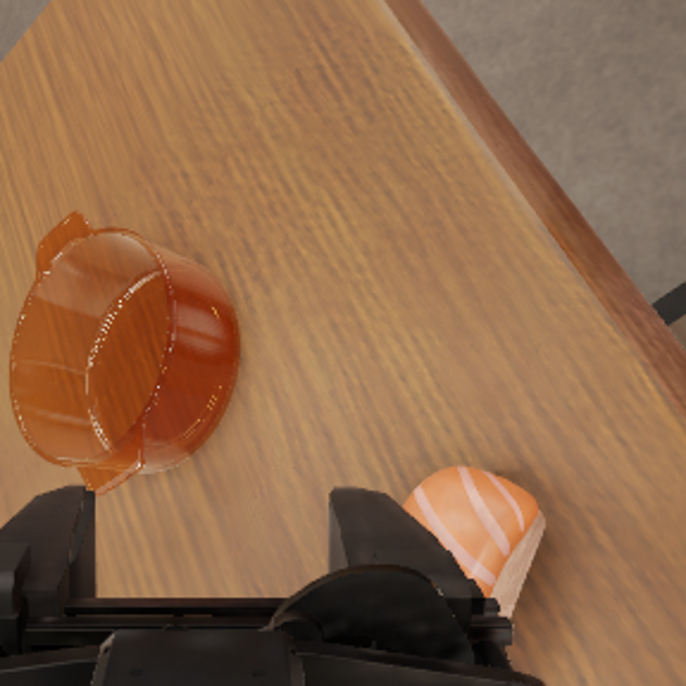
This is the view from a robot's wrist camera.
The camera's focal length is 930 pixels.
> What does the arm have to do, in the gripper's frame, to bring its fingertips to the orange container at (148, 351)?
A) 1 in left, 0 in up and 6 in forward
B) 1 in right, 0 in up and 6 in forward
A
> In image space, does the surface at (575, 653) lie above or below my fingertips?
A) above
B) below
B
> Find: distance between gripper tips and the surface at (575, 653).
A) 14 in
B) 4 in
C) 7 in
B
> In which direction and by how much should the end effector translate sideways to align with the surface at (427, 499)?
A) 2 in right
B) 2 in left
A
